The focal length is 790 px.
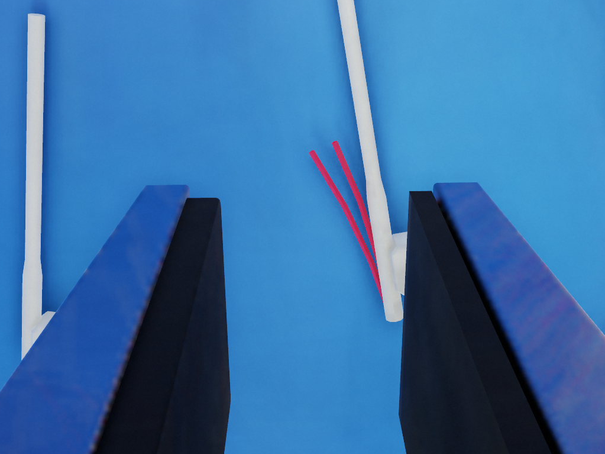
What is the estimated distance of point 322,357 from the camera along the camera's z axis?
0.135 m

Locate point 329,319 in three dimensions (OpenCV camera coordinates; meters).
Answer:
(0.005, 0.015, 0.132)

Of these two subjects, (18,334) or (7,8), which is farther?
(18,334)

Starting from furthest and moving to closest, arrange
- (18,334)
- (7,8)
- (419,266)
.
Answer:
(18,334) → (7,8) → (419,266)

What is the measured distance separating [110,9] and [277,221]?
0.132ft

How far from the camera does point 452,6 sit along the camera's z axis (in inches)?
4.44

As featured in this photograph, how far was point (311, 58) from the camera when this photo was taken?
0.115m

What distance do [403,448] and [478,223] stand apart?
0.293 ft

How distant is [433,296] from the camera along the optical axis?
0.059 metres

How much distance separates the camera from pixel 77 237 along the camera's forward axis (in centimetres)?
12.6

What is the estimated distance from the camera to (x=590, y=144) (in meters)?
0.121

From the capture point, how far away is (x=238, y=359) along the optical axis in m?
0.135

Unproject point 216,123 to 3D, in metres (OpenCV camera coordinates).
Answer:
(-0.013, -0.016, 0.119)

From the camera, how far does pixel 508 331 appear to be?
48mm

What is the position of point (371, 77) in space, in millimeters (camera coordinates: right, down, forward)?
(10, -22, 116)

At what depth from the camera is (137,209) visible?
0.220ft

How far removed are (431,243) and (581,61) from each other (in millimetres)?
68

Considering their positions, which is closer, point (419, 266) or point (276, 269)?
point (419, 266)

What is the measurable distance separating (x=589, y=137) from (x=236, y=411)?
7.4 centimetres

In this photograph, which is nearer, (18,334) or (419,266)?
(419,266)

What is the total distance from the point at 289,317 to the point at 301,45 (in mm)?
45

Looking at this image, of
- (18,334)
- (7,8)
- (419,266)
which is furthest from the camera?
(18,334)
